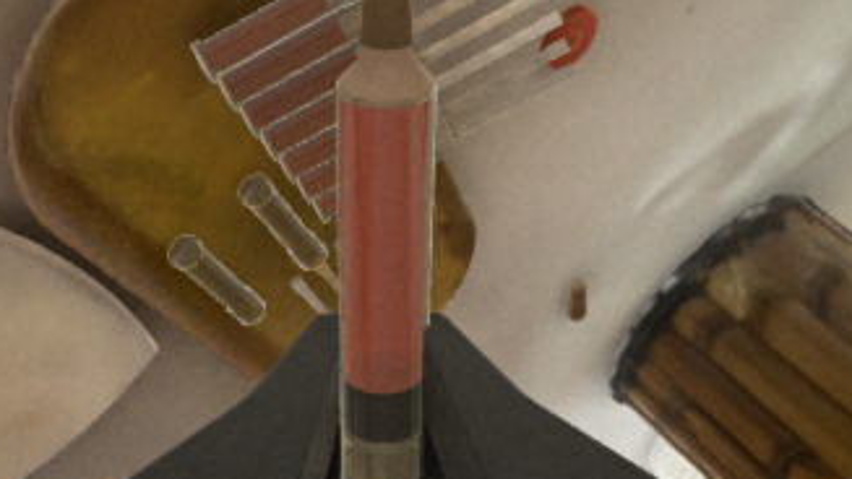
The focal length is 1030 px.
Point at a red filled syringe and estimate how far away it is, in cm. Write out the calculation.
Position in the image: (394, 178)
Edges: (339, 246), (432, 246)
Span in the image = 432 - 339 = 93 px
Physical span ~ 1.0 cm
Distance = focal length * physical span / span in the image = 1030 * 1.0 / 93 = 11.1 cm
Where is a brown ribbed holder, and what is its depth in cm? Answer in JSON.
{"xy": [741, 381], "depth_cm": 50.6}
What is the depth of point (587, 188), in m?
0.408
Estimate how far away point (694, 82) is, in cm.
40.3
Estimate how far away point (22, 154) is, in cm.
21.9
